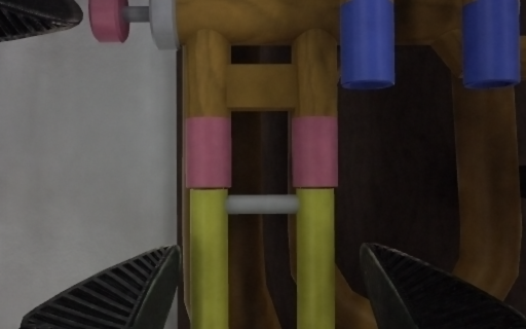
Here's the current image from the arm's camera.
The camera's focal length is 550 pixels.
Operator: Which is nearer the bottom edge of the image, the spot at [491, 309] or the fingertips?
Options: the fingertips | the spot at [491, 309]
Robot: the spot at [491, 309]
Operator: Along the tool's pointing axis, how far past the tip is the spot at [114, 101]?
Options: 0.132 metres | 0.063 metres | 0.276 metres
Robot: 0.132 metres
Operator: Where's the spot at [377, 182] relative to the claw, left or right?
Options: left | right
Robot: right
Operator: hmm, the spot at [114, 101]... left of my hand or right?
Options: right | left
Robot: left
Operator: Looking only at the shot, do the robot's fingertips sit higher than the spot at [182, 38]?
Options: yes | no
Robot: no
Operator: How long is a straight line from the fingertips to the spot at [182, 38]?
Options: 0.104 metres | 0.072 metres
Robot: 0.072 metres
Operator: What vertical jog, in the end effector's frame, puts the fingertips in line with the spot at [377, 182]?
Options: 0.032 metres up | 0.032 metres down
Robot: 0.032 metres down
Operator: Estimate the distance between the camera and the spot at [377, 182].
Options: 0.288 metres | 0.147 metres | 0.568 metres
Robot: 0.288 metres
